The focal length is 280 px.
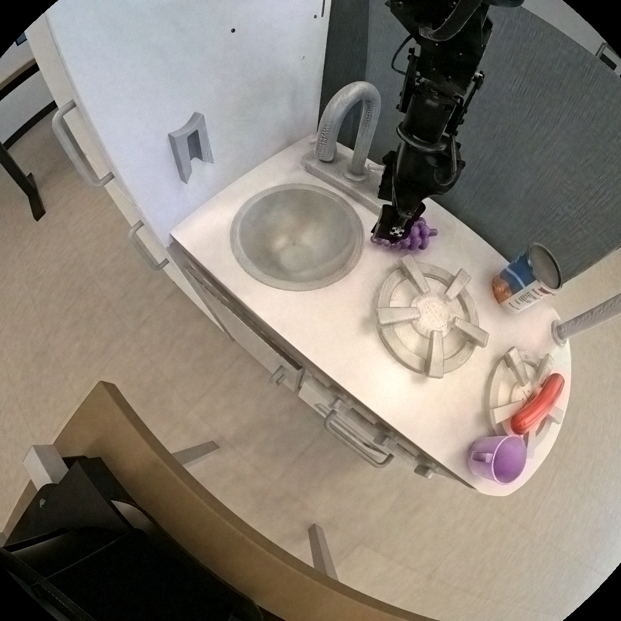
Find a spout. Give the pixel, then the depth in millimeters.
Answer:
[370, 115], 245 millimeters

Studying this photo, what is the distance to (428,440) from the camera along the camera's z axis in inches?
9.50

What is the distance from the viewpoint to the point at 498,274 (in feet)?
1.002

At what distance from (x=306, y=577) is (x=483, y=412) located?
24.6cm

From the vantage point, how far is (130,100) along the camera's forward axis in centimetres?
14.9

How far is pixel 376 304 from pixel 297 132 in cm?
29.7

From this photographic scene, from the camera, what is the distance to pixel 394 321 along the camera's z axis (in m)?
0.259

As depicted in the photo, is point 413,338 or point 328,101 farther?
point 328,101

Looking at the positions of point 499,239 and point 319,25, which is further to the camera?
point 499,239

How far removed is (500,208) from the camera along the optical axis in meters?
0.330

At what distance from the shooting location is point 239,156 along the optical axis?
0.314 m

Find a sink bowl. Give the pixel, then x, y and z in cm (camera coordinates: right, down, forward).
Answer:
(316,235), at (0.8, -10.5, 37.6)

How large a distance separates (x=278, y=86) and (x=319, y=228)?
206 millimetres

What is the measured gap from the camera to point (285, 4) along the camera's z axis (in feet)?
0.531

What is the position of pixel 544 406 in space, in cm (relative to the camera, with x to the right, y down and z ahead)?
(25.7, 10.5, 21.3)

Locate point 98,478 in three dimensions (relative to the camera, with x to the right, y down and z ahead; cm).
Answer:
(-9.3, 7.4, 8.0)

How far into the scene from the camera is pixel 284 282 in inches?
11.43

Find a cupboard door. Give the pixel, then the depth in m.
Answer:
[283,365], 0.380 m

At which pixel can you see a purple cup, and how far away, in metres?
(504, 470), 0.207 metres

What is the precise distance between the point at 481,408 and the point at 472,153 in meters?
0.336

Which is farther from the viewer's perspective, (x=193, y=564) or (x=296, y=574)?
(x=296, y=574)
